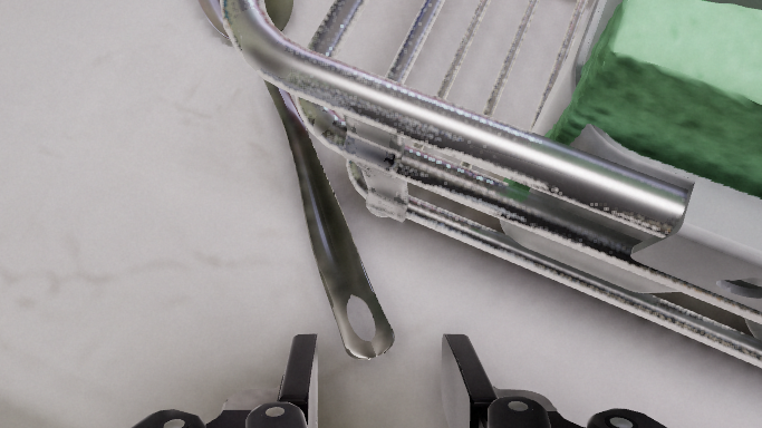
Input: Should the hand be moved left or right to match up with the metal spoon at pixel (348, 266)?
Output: left
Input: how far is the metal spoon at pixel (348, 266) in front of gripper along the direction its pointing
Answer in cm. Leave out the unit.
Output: 5.0
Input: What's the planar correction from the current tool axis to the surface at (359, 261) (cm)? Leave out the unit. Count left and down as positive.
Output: +0.7, -1.9
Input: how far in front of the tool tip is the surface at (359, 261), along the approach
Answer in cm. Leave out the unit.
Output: 5.1
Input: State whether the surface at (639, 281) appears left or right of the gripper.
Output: right
